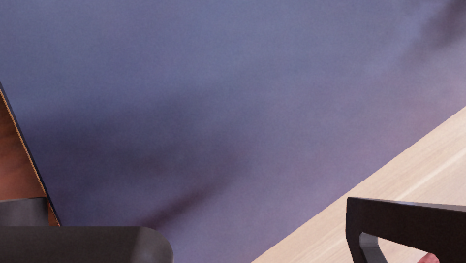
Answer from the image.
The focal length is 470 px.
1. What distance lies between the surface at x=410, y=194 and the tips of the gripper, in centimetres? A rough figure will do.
36
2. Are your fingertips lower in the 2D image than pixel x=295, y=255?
no
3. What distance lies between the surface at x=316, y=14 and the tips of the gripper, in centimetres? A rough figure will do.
9
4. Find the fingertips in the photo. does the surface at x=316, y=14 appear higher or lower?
higher
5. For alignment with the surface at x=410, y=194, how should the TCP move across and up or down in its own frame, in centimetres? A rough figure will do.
20 to the right and 11 down
